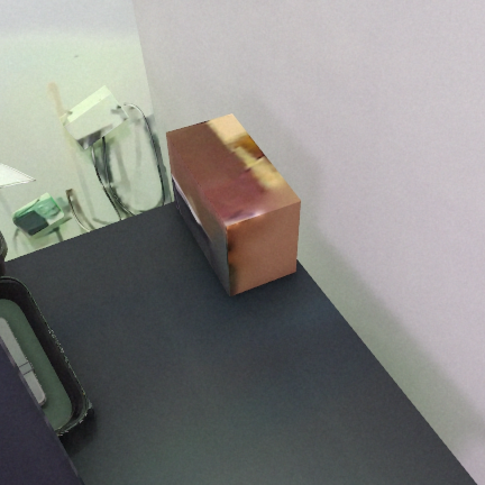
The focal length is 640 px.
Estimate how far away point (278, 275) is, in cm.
85.3
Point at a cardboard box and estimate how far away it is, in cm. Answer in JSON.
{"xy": [239, 208], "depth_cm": 76.0}
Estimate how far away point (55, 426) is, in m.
0.654
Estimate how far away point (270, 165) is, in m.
0.815
